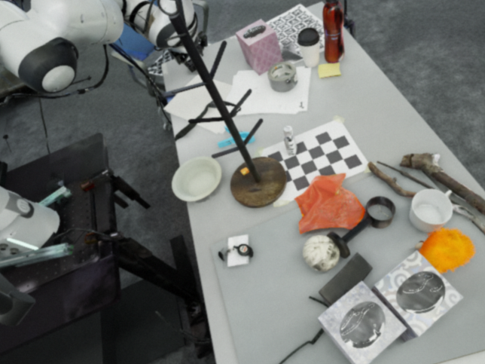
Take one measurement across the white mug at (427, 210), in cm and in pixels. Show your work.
Physical size ≈ 9.1 cm
Opposite edges: (410, 210), (452, 210)
Size in the image = 452 − 410 = 42 px
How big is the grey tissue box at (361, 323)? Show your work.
Physical size ≈ 12.1 cm
Opposite edges: (337, 346), (383, 303)
Size in the image = √((383 − 337)² + (346 − 303)²) = 63 px
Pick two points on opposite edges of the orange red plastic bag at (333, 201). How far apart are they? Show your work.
Physical size ≈ 16.0 cm
Opposite edges: (299, 205), (358, 199)
Size in the image = √((358 − 299)² + (205 − 199)²) = 59 px
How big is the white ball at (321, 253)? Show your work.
Physical size ≈ 8.5 cm
Opposite edges: (302, 253), (339, 253)
Size in the image = 339 − 302 = 37 px
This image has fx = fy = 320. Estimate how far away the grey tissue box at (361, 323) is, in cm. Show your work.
Depth = focal length × physical size ÷ size in the image = 320 × 12.1 ÷ 63 = 61.5 cm
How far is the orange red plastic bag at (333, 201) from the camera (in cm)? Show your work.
Depth = focal length × physical size ÷ size in the image = 320 × 16.0 ÷ 59 = 86.8 cm
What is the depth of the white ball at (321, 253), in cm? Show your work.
Depth = focal length × physical size ÷ size in the image = 320 × 8.5 ÷ 37 = 73.5 cm
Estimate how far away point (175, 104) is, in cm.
120.8
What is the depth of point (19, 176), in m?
1.058
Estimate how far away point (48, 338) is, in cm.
141.3
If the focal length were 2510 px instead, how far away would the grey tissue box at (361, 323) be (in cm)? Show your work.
Depth = focal length × physical size ÷ size in the image = 2510 × 12.1 ÷ 63 = 482.1 cm
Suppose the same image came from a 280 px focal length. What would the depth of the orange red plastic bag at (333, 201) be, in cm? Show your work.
Depth = focal length × physical size ÷ size in the image = 280 × 16.0 ÷ 59 = 75.9 cm
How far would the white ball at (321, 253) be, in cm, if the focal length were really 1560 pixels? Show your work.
Depth = focal length × physical size ÷ size in the image = 1560 × 8.5 ÷ 37 = 358.4 cm
